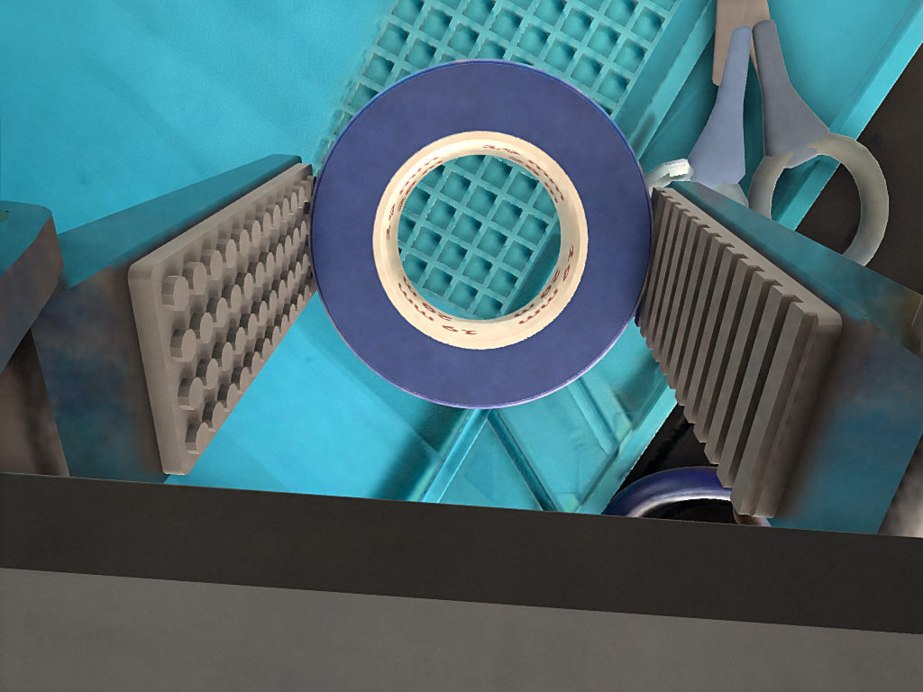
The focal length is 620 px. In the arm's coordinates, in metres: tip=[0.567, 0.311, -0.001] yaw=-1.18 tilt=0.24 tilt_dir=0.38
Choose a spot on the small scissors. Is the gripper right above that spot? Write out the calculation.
Small scissors: pixel (739, 20)
Spot straight below the gripper: (477, 229)
Gap right in the image: about 0.058 m
Gap up in the image: about 0.053 m
Image right, in the arm's axes = (cos(yaw), sin(yaw)) = (cos(-1.18), sin(-1.18)) = (0.381, -0.925)
Image up, in the arm's axes = (-sin(yaw), cos(yaw)) = (0.925, 0.381)
Move = gap right * image right + gap up * image up = 0.058 * (0.381, -0.925) + 0.053 * (0.925, 0.381) = (0.071, -0.033) m
New position = tip + move = (0.567, 0.311) + (0.071, -0.033) = (0.638, 0.278) m
Length of the move = sqrt(0.071^2 + (-0.033)^2) = 0.078 m
Lined up (within 0.02 m)? 0.078 >= 0.02, so no
